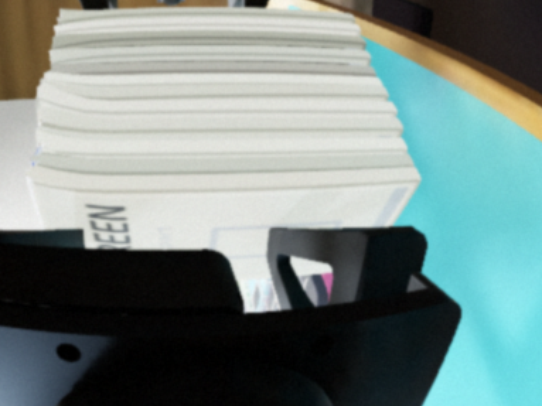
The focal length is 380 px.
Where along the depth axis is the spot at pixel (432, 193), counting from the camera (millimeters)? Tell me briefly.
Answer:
Around 157 mm.
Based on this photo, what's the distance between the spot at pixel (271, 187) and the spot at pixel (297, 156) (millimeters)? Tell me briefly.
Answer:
Around 22 mm.
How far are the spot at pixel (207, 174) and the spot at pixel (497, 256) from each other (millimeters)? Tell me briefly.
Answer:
About 112 mm.
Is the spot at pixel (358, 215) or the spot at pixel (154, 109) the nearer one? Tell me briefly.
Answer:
The spot at pixel (154, 109).
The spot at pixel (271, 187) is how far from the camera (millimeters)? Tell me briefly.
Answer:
About 144 mm.
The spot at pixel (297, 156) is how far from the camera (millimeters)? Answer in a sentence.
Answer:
It's roughly 157 mm from the lens.
